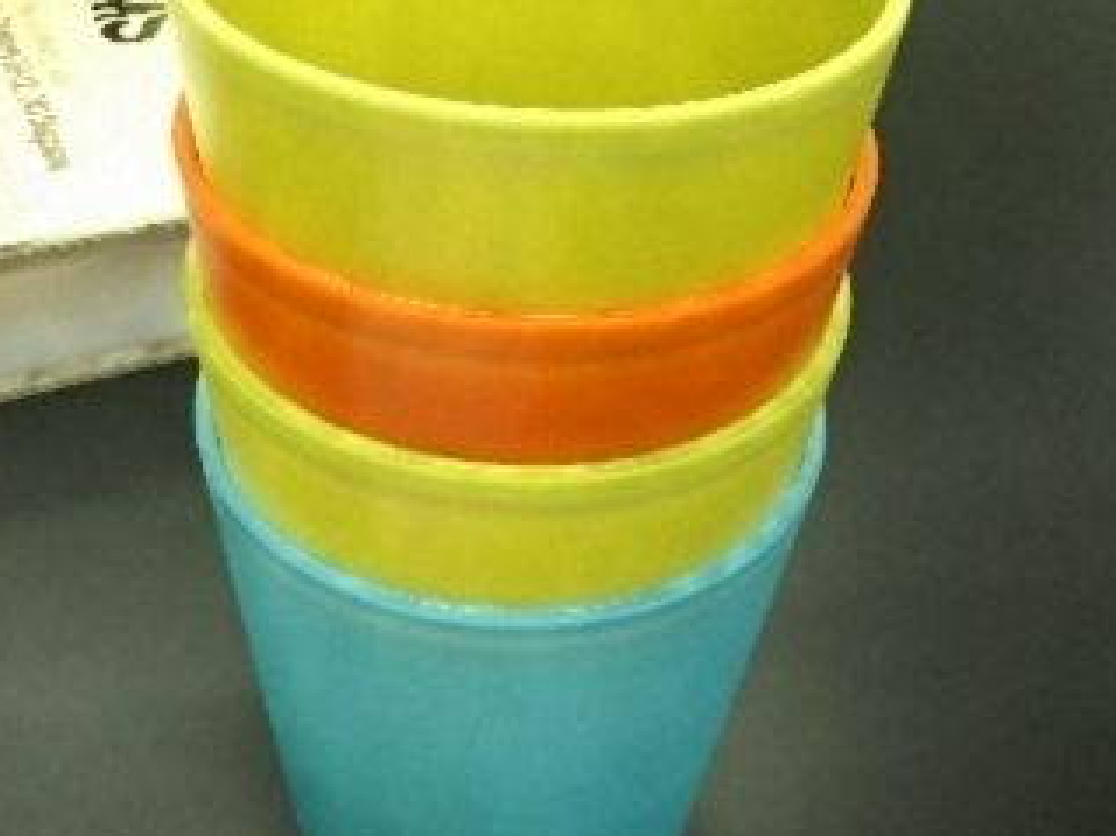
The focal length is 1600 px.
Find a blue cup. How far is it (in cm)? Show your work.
Pixel: (533, 708)
Edges: (241, 613), (755, 641)
Span in the image = √((755 − 241)² + (641 − 613)²) = 515 px
Actual span ≈ 6.1 cm
Depth = focal length × actual span ÷ span in the image = 1600 × 6.1 ÷ 515 = 19.0 cm
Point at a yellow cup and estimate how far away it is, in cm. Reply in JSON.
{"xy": [638, 22], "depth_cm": 20.9}
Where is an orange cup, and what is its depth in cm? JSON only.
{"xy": [404, 341], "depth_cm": 14.9}
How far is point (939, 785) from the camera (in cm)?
25.4
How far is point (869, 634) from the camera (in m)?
0.28
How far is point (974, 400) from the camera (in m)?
0.34
